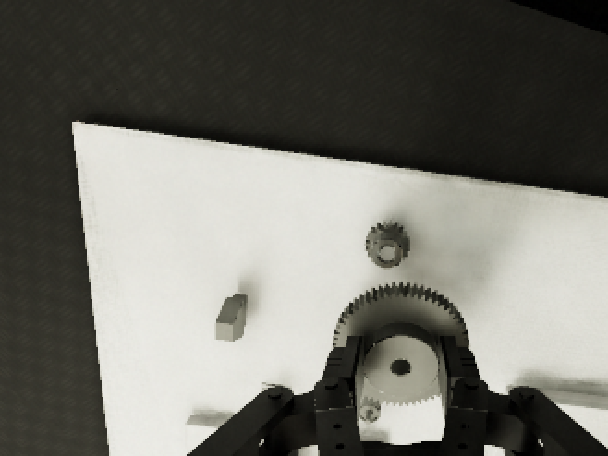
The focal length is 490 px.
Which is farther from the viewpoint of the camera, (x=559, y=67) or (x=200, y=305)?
(x=200, y=305)

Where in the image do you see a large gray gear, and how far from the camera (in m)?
(413, 320), 0.206 m

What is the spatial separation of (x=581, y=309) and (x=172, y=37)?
239 mm

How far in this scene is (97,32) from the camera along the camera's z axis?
258 mm

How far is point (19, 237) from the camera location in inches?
11.68

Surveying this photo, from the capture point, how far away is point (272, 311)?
273mm

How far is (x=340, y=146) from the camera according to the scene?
24.9 centimetres

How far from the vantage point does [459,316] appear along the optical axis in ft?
0.670

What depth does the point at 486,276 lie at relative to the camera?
243 millimetres

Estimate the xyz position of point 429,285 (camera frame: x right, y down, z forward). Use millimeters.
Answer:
(67, 31, 251)

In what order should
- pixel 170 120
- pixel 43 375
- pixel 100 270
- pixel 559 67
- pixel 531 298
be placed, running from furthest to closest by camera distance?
pixel 43 375, pixel 100 270, pixel 170 120, pixel 531 298, pixel 559 67

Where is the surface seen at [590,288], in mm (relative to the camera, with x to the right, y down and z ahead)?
(150, 31, 233)

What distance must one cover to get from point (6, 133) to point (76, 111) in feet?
0.126

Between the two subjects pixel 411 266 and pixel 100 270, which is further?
pixel 100 270

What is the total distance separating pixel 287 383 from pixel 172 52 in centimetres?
17.7

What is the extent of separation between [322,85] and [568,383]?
20.6 centimetres

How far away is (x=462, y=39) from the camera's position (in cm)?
22.4

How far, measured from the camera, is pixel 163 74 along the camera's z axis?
0.844 ft
